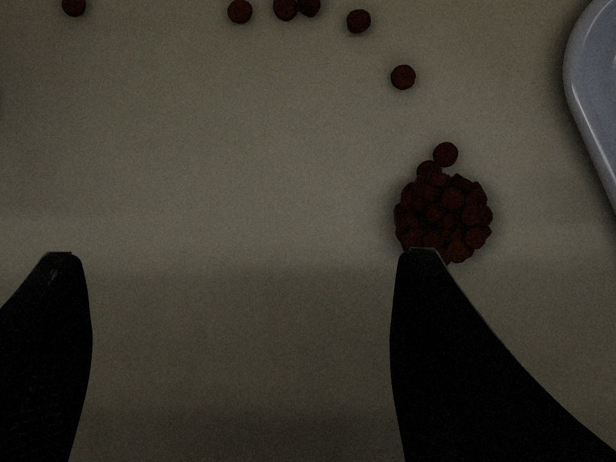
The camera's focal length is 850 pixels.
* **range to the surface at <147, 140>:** 279 mm
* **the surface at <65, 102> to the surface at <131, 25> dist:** 34 mm
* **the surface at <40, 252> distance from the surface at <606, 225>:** 185 mm
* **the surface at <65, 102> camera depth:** 281 mm
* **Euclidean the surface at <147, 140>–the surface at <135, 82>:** 20 mm
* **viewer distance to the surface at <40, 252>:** 282 mm
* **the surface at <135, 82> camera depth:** 279 mm
